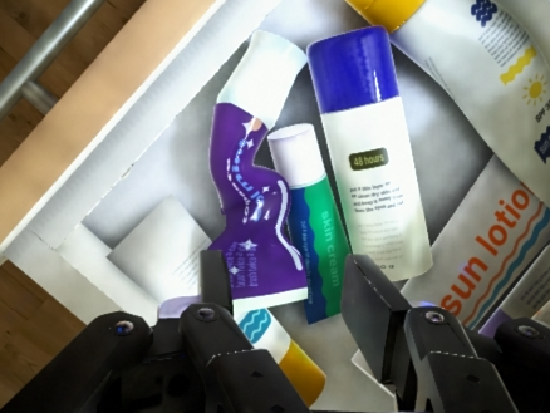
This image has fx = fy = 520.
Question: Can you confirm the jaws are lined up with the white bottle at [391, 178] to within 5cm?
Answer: Nope

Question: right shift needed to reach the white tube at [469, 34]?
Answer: Yep

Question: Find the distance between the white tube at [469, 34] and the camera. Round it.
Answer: 24cm

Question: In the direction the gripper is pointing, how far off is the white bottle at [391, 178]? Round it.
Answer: 7cm

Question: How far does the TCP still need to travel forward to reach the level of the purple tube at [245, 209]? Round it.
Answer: 8cm

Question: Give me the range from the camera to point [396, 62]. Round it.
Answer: 27cm

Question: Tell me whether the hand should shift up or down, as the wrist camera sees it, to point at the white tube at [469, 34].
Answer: Up

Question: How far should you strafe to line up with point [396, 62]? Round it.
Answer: 8cm right

